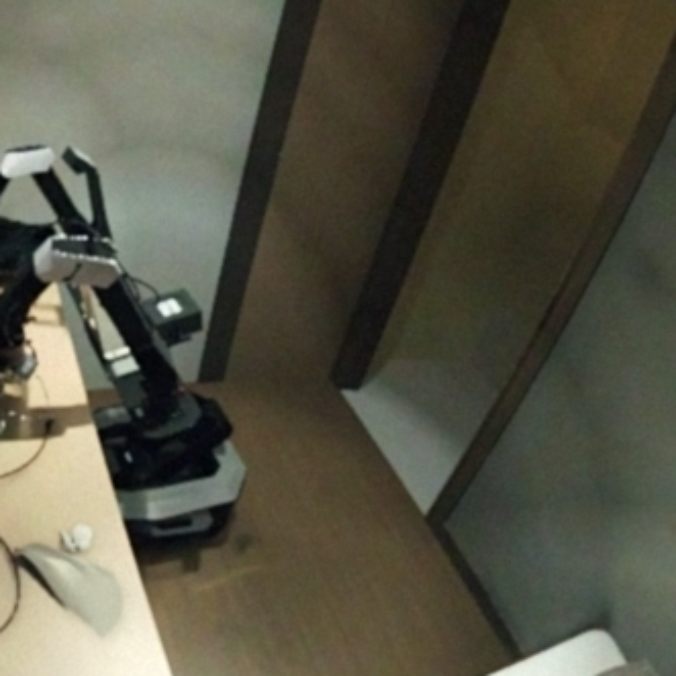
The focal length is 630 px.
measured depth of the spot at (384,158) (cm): 245
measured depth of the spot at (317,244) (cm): 256
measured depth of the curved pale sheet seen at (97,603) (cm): 89
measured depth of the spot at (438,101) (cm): 231
